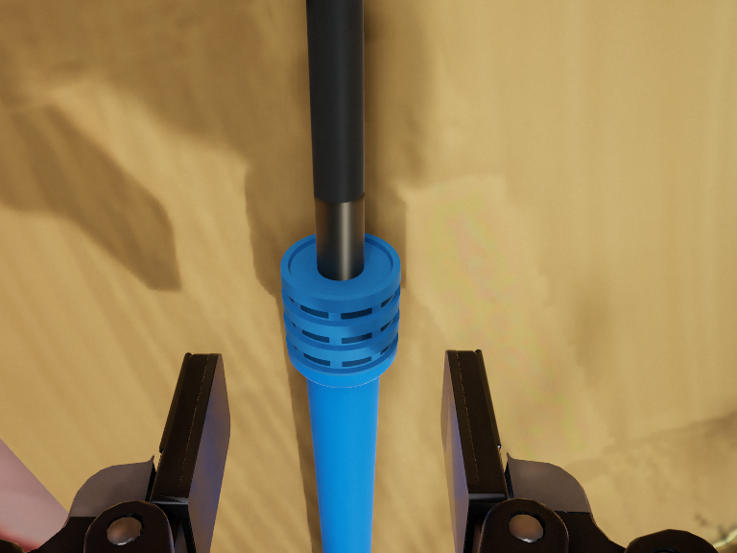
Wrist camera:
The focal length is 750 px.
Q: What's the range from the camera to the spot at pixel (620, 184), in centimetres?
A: 15.4
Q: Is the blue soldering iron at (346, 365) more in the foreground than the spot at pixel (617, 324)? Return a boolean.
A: true
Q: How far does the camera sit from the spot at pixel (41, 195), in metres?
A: 0.154
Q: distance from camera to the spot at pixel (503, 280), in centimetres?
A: 16.7
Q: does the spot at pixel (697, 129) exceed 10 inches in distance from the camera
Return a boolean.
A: false
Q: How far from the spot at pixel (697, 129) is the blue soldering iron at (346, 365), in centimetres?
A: 8.3
